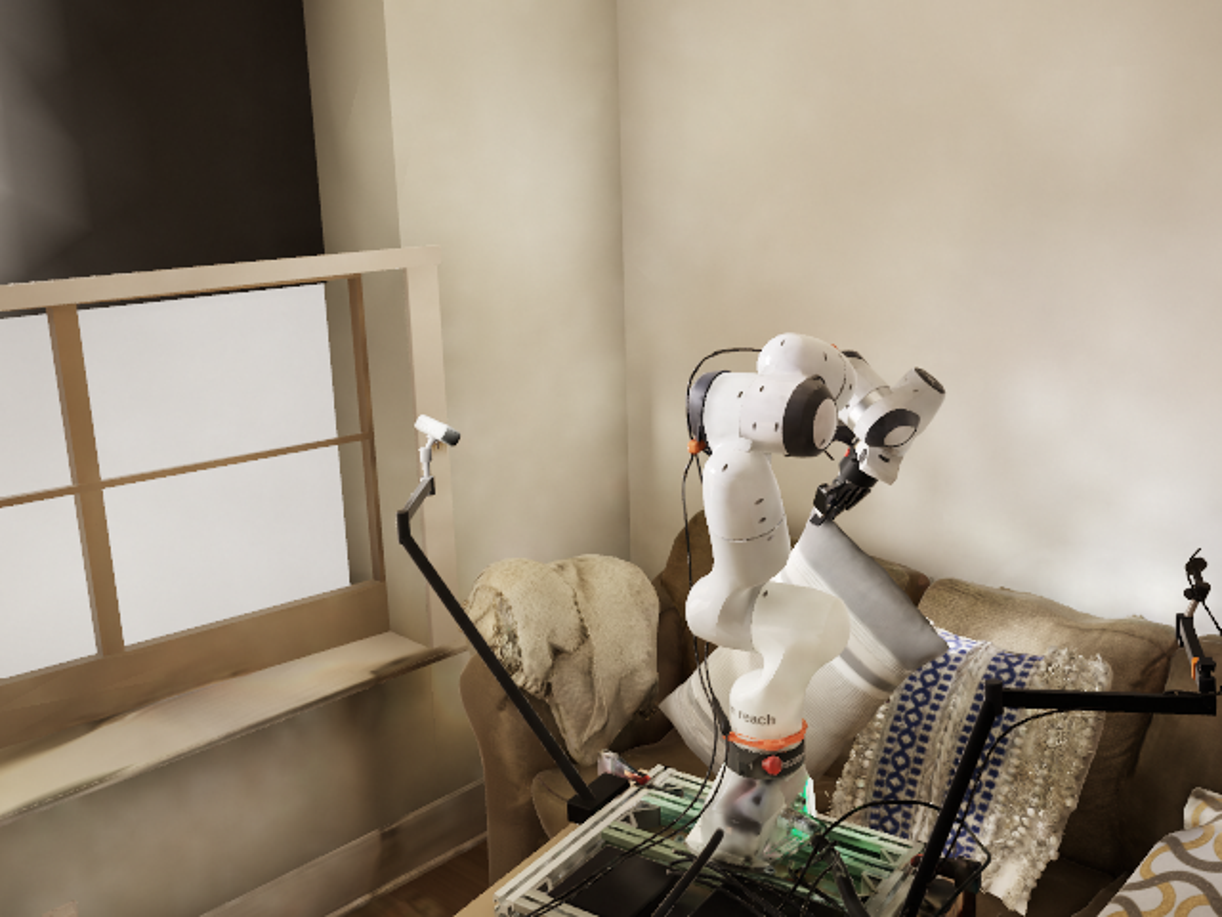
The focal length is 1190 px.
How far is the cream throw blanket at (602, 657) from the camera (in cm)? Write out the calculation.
Real span: about 47.4 cm
Endpoints: (525, 558), (648, 717)
Span in the image = sqrt((648 - 525)^2 + (717 - 558)^2) = 201 px
Depth = focal length * real span / span in the image = 1190 * 47.4 / 201 = 280.6 cm
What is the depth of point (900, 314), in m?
2.784
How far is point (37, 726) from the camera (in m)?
2.632
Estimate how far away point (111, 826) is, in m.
2.512
